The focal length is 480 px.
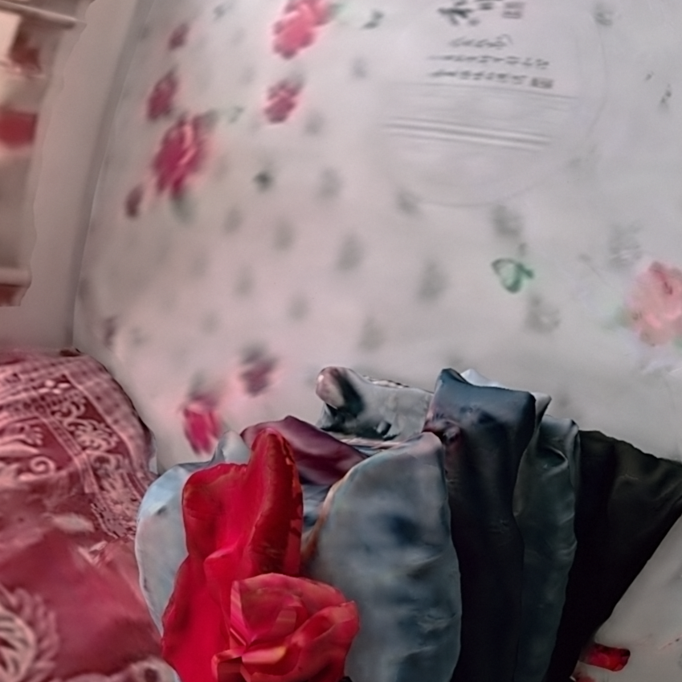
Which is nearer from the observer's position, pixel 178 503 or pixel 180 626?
pixel 180 626

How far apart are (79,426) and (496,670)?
0.855 m

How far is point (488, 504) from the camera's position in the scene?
0.882 feet

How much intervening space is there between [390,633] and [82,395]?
2.999ft

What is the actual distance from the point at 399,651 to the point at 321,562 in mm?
57

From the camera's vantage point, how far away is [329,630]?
0.129m

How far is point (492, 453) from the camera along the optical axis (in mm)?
275

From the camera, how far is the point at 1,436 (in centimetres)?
74.4

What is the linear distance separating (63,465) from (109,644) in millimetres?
359

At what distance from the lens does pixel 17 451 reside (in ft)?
2.358

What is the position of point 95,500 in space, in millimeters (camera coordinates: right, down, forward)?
(-418, 273, 712)

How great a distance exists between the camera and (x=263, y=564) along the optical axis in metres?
0.163

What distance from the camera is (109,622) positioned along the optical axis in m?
0.484

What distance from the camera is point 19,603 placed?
46.3 cm

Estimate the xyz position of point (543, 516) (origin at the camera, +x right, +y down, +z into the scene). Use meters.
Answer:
(0.153, 0.132, 0.321)

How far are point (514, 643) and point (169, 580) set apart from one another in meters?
0.238

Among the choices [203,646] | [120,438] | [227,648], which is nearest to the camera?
[227,648]

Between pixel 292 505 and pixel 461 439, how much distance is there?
0.406 feet

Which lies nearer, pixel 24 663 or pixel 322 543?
pixel 322 543

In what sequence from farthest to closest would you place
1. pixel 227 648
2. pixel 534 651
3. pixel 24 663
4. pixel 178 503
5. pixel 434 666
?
pixel 24 663 > pixel 534 651 > pixel 178 503 > pixel 434 666 > pixel 227 648

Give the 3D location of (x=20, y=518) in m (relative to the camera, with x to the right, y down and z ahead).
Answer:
(-0.503, 0.280, 0.597)

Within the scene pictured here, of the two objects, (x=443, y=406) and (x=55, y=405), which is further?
(x=55, y=405)

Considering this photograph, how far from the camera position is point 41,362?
963 mm
